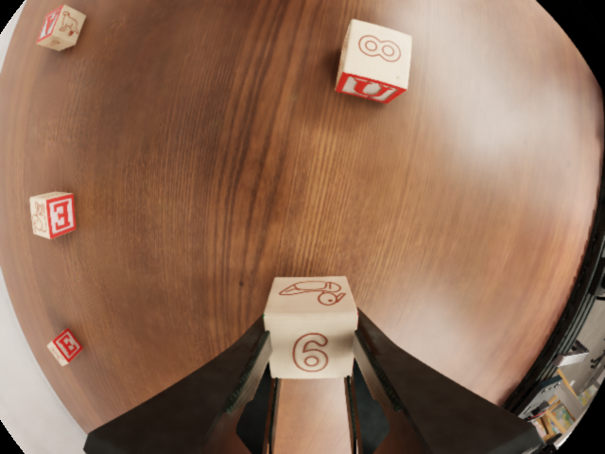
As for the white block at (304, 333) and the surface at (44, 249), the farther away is the surface at (44, 249).
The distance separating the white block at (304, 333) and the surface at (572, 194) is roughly 25.7 cm.
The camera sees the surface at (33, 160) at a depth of 12.5 cm.
